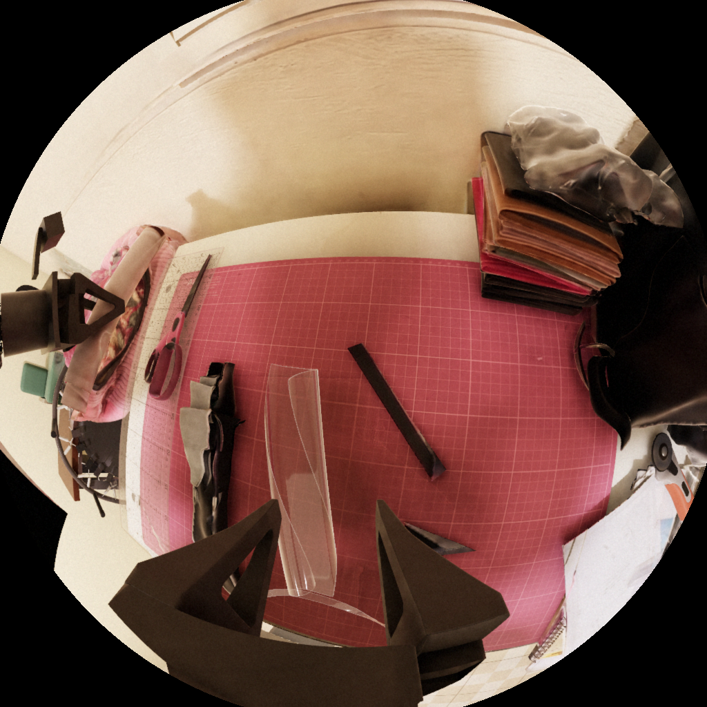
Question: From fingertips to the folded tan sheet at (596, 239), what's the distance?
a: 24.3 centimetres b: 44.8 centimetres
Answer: a: 24.3 centimetres

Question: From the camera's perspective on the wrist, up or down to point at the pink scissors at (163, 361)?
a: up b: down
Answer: a: up

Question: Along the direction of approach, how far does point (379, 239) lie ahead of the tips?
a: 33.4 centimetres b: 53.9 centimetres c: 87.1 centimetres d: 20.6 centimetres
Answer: d: 20.6 centimetres

